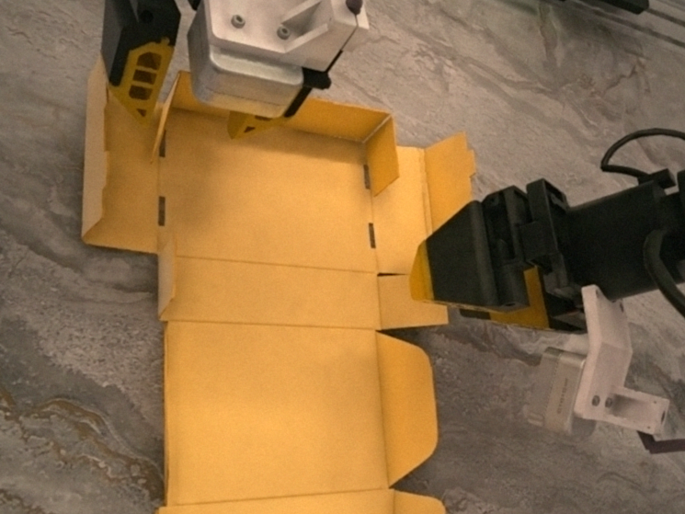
Based on this photo, what's the distance between the yellow unfolded box @ (257, 453) and the spot at (75, 12)? Give it in cm. Round it. Answer in JSON. -> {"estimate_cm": 29}
Based on this photo, what's the distance between the spot at (457, 486) and the spot at (50, 272)? Give it in cm. Round it. Answer in JSON. -> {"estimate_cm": 29}
Based on this photo, what's the distance between the spot at (539, 162) and the spot at (68, 118)? Give it in cm. Round it. Answer in JSON. -> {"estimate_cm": 37}
Based on this photo, what's the distance between the spot at (359, 454) and the spot at (63, 445)? Give it in cm. Round it. Answer in JSON. -> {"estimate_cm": 17}
State how much farther from the camera the spot at (457, 486) is than the spot at (50, 272). Give it in cm. Round it. Answer in JSON. -> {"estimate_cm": 8}
Depth of the yellow unfolded box @ (257, 453) from the viewer? Give it in cm. Round it. Answer in JSON. -> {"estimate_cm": 39}
Determine whether the spot at (68, 118) or the spot at (63, 445) is closer to the camera. Answer in JSON. -> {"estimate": "spot at (63, 445)"}
